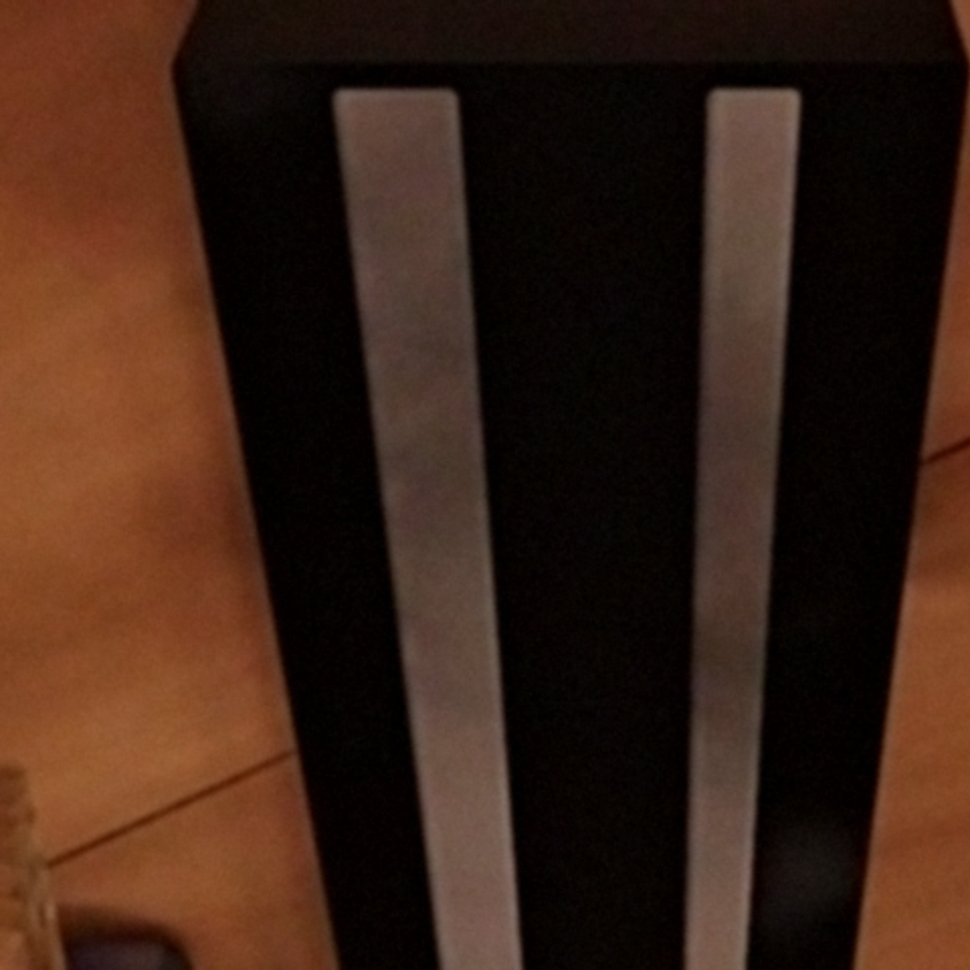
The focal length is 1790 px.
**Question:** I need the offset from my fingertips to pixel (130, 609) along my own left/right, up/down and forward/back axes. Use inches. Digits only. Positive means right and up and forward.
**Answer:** -2.0, 0.4, 1.0

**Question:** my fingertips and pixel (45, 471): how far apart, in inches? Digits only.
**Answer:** 2.6

